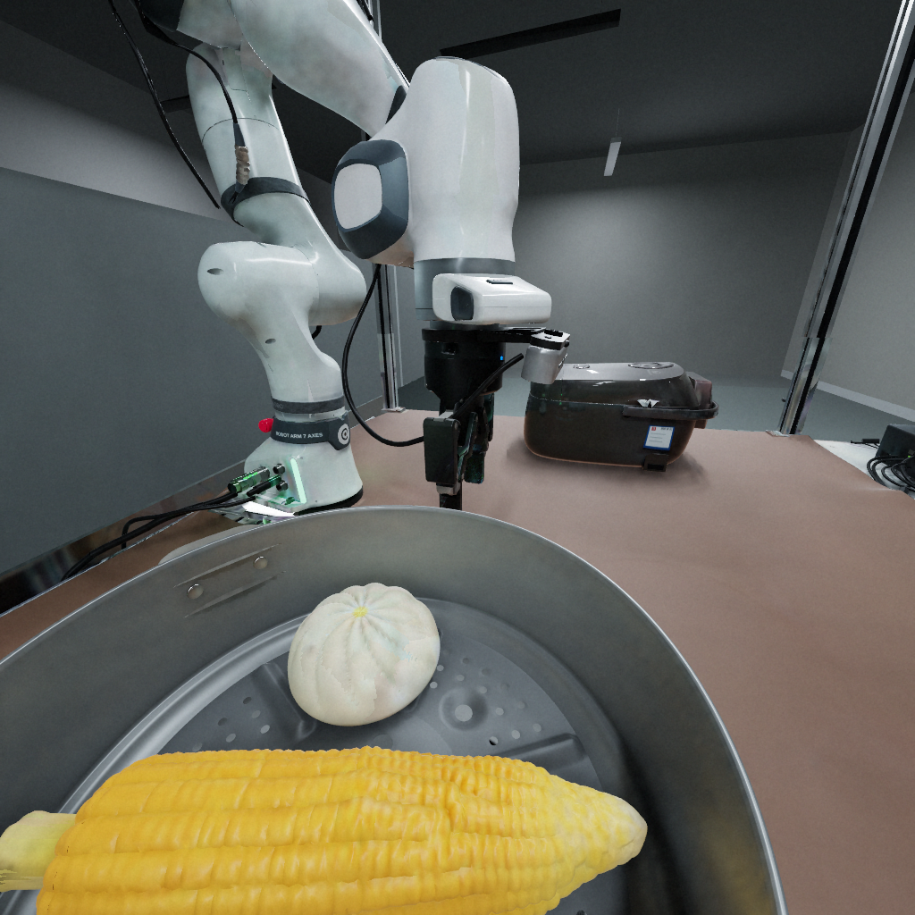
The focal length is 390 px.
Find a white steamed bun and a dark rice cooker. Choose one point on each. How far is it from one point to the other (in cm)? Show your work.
White steamed bun: pixel (373, 631), depth: about 19.5 cm
Dark rice cooker: pixel (644, 398), depth: about 73.9 cm
Gap in the image plane: about 44.9 cm
Depth gap = 73.9 - 19.5 = 54.4 cm
Distance = sqrt(gap in the image plane^2 + depth gap^2) = sqrt(44.9^2 + 54.4^2) = 70.5 cm
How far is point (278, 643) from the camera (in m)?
0.24
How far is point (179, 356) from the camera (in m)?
1.17
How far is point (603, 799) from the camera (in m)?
0.13
